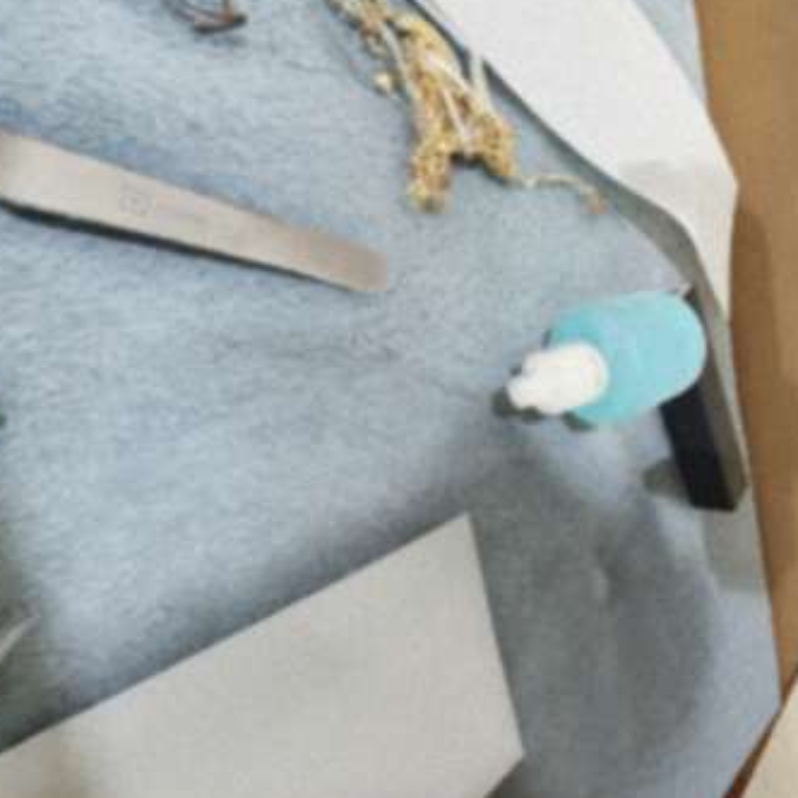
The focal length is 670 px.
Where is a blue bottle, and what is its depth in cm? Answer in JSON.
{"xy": [669, 330], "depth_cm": 19.2}
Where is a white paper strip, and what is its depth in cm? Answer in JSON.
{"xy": [616, 94], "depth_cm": 22.1}
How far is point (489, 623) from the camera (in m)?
0.184
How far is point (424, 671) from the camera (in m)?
0.164
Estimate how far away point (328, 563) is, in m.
0.149
